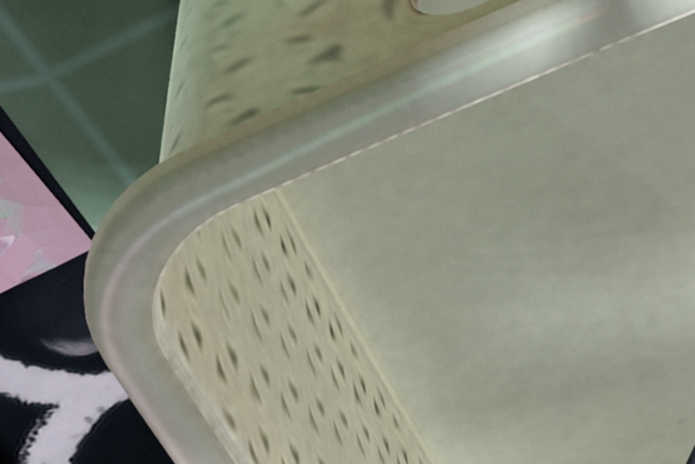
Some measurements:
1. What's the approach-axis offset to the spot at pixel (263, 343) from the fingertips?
10.3 centimeters.
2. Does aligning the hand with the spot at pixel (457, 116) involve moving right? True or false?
True.
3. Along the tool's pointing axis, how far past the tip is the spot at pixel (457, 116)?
16.6 centimeters.
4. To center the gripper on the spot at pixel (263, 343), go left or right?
Right.
